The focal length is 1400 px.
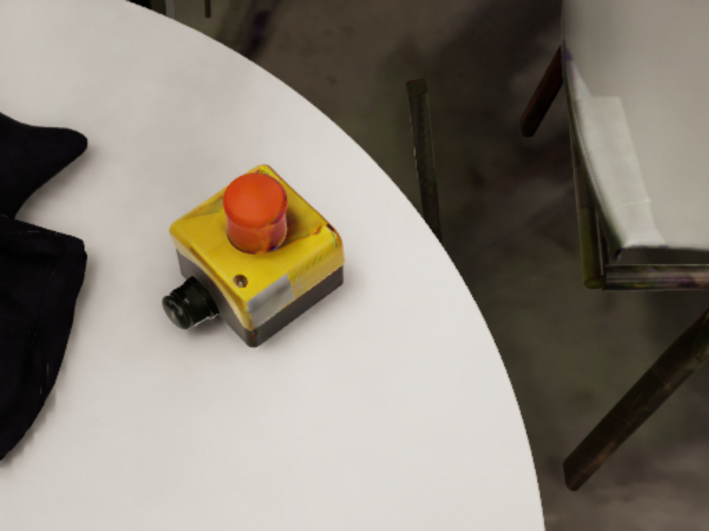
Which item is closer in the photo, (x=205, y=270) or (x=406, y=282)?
(x=205, y=270)

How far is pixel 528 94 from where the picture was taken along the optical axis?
188.2 cm

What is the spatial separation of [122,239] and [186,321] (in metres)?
0.087

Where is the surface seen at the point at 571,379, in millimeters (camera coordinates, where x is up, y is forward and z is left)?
(-136, 1662, -257)

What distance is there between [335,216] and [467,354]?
0.130 m

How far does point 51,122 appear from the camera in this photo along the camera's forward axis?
3.107 feet

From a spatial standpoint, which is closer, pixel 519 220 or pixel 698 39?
pixel 698 39

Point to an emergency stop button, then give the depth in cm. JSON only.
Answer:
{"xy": [252, 223], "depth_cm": 80.0}

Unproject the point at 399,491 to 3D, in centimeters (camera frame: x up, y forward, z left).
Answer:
(-13.3, 82.1, -2.6)

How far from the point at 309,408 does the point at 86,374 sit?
13.7 centimetres

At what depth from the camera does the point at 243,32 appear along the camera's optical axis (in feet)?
6.262

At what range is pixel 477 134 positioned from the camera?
72.51 inches

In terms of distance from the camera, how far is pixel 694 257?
1762 millimetres

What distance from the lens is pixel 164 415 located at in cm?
83.8

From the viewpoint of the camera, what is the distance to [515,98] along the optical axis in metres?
1.877

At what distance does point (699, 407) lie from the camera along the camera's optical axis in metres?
1.653

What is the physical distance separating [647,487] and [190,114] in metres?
0.857

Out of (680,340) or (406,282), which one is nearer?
(406,282)
